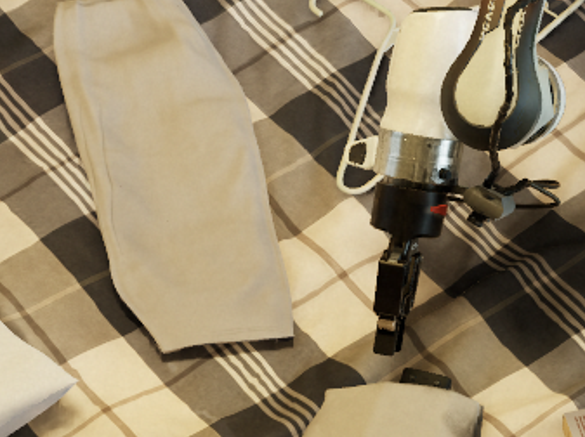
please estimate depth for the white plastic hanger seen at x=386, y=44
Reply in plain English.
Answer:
From where the picture was taken, the white plastic hanger seen at x=386, y=44 is about 3.73 m away.
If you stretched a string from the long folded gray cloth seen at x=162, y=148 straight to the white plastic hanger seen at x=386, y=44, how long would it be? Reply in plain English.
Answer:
The real-world distance between the long folded gray cloth seen at x=162, y=148 and the white plastic hanger seen at x=386, y=44 is approximately 0.30 m.
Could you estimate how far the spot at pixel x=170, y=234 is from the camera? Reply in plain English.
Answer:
The camera sees the spot at pixel x=170, y=234 at a depth of 3.54 m.
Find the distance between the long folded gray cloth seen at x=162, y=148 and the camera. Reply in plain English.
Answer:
Seen from the camera, the long folded gray cloth seen at x=162, y=148 lies at a depth of 3.62 m.
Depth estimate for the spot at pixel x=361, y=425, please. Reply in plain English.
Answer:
The depth of the spot at pixel x=361, y=425 is 3.34 m.
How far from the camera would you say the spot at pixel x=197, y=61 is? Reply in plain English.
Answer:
The z-distance from the camera to the spot at pixel x=197, y=61 is 3.68 m.
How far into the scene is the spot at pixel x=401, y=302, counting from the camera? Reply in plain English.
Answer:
In camera coordinates, the spot at pixel x=401, y=302 has a depth of 3.34 m.
